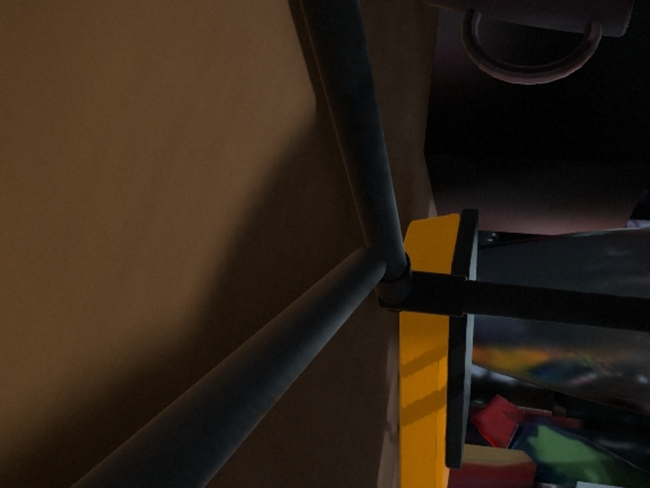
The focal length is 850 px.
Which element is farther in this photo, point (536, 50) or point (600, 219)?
point (600, 219)

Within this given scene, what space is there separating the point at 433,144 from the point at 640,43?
5.29 inches

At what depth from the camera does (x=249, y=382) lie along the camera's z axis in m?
0.159

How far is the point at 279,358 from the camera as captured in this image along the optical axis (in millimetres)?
176

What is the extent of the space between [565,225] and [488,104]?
0.145 meters

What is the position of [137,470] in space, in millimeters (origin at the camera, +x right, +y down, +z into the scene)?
(-26, 31, 116)

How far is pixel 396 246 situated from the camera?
324 mm

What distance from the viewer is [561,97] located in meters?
0.509

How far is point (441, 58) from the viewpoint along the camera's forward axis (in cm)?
53.1

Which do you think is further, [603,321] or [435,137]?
[435,137]

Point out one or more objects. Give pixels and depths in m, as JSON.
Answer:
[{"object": "black phone", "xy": [458, 420], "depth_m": 0.482}, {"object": "dark grey bar", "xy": [249, 383], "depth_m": 0.159}]

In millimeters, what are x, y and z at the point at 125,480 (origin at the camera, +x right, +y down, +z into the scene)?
(-27, 32, 113)

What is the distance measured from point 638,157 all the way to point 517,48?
99 millimetres

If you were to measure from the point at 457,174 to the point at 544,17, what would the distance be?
0.145 meters

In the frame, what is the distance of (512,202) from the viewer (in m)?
0.584

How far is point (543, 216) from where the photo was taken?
1.983ft

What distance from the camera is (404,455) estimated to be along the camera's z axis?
1.670ft

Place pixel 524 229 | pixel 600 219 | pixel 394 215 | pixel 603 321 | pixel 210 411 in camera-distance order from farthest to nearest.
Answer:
1. pixel 524 229
2. pixel 600 219
3. pixel 603 321
4. pixel 394 215
5. pixel 210 411
